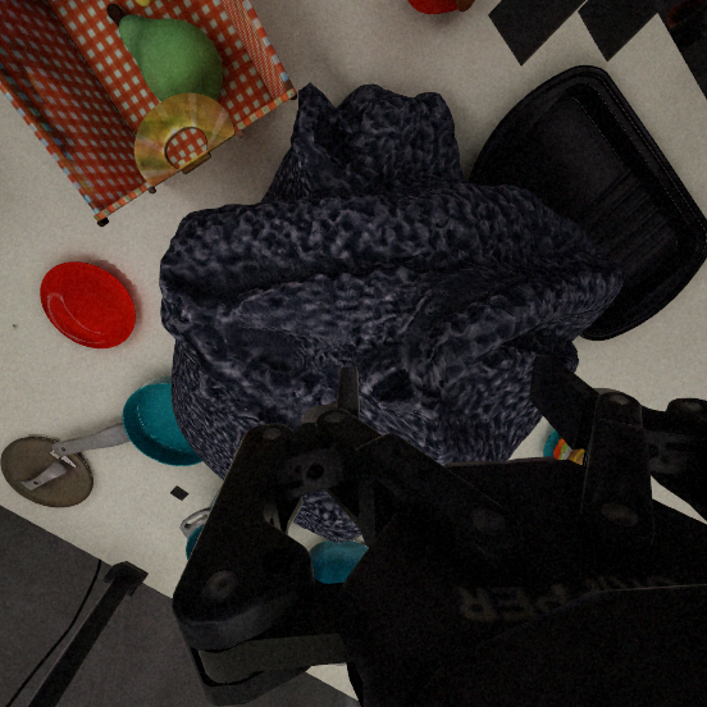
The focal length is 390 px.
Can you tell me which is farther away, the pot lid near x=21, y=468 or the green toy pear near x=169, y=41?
The pot lid
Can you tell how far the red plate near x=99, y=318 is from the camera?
Around 0.446m
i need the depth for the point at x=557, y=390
Around 0.142m
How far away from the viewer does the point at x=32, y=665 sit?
Around 0.791m
